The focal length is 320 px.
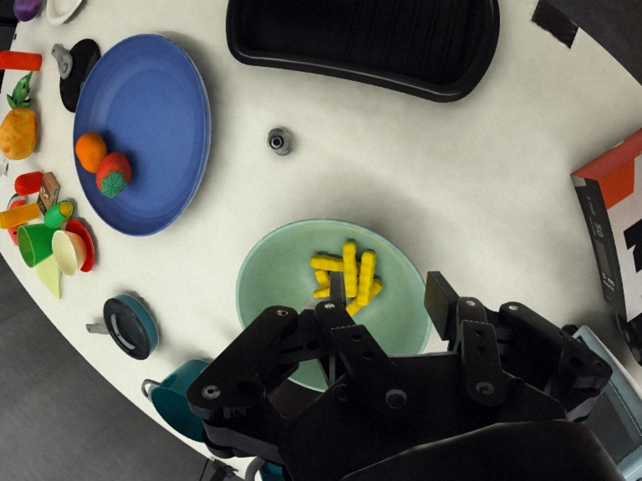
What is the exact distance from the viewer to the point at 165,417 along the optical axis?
1.294 ft

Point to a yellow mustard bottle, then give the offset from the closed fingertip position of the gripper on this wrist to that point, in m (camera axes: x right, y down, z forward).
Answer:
[34, 212], offset (-0.613, -0.080, 0.282)

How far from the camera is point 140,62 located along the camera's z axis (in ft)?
1.022

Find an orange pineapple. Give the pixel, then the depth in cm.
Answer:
(12, 139), 35.1 cm

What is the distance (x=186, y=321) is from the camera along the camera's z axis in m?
0.416

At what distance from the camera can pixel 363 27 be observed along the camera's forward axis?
0.826 feet

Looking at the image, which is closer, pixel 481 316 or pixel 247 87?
pixel 481 316

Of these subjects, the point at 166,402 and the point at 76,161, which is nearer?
the point at 76,161

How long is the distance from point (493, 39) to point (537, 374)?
0.839 ft

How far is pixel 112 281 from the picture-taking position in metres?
0.443

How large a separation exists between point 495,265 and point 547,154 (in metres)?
0.124

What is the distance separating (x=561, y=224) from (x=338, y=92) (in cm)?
26.0

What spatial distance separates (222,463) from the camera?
1.712 feet

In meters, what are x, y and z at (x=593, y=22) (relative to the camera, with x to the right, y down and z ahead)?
(0.990, -0.795, 0.644)

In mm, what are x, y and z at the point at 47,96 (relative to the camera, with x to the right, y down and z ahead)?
(-501, -264, 383)

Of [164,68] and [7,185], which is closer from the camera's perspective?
[164,68]

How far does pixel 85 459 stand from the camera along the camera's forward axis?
1.698ft

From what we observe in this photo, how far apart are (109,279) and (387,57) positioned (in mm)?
513

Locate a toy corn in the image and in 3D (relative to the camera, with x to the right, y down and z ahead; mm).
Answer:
(56, 216), at (-436, -39, 394)

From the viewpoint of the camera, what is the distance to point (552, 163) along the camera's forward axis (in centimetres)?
24.4
